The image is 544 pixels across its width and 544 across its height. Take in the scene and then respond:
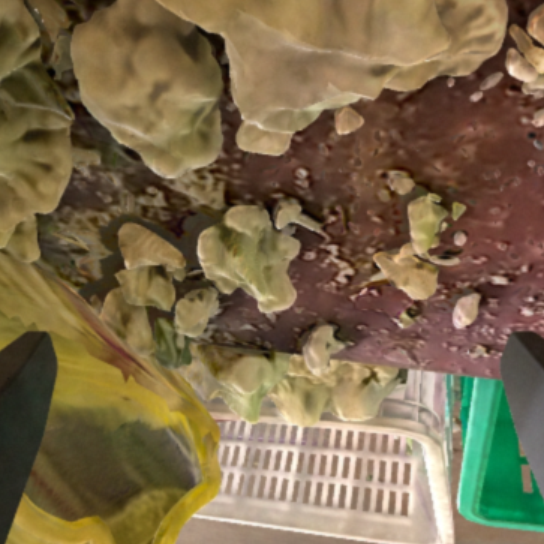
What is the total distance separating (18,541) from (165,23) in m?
0.265

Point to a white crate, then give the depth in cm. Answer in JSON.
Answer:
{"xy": [424, 520], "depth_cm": 82.3}

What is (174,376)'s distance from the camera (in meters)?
0.443

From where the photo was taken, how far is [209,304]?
40.9 cm

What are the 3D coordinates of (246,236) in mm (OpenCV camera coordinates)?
(-14, -20, 350)

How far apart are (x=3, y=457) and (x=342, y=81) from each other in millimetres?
156

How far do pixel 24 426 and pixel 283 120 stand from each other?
0.516ft

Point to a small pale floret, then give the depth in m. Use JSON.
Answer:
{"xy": [266, 276], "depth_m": 0.363}

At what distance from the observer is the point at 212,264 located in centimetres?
34.9

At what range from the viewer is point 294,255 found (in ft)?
1.221

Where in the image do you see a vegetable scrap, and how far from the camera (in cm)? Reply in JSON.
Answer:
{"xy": [161, 295], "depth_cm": 39.7}

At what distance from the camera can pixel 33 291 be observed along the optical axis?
1.164ft

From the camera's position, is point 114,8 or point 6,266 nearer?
point 114,8

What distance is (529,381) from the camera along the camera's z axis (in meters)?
0.113

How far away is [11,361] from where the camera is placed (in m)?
0.106

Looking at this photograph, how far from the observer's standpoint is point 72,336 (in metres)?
0.338

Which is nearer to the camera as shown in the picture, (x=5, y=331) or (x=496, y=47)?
(x=496, y=47)

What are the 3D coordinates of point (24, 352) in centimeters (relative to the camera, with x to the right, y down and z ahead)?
(-4.3, 1.4, 10.9)

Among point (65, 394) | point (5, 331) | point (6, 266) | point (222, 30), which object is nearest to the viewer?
point (222, 30)

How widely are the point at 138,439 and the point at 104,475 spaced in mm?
40
